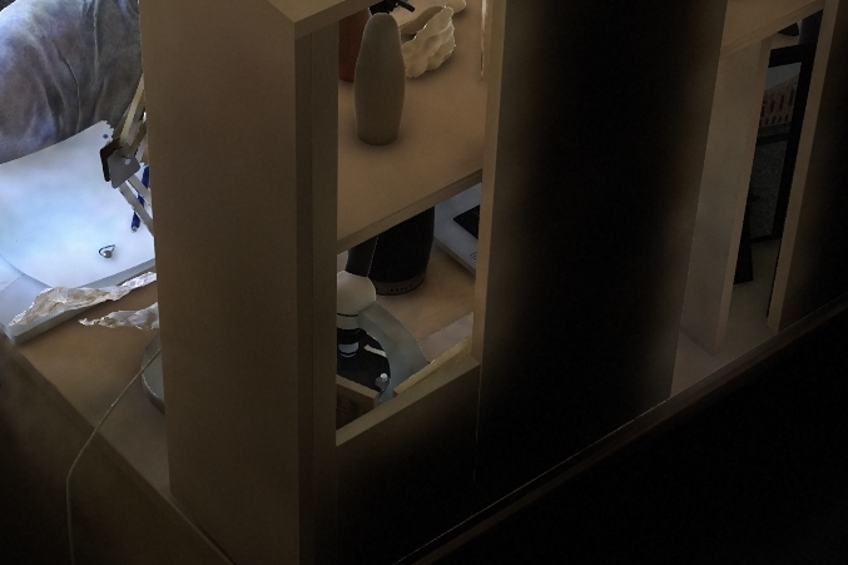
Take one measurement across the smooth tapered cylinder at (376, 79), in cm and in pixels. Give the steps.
True size ≈ 4.7 cm
Opposite edges: (354, 79), (405, 79)
Size in the image = 405 - 354 = 51 px
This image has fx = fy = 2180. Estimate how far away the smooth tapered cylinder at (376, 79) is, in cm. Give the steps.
Distance = focal length · true size / size in the image = 2180 · 4.7 / 51 = 200.9 cm
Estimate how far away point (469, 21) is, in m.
2.212
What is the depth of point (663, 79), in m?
2.123
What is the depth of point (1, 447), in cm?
277.7
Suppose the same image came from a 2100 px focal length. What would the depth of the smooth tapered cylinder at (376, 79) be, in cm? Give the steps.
Distance = focal length · true size / size in the image = 2100 · 4.7 / 51 = 193.5 cm
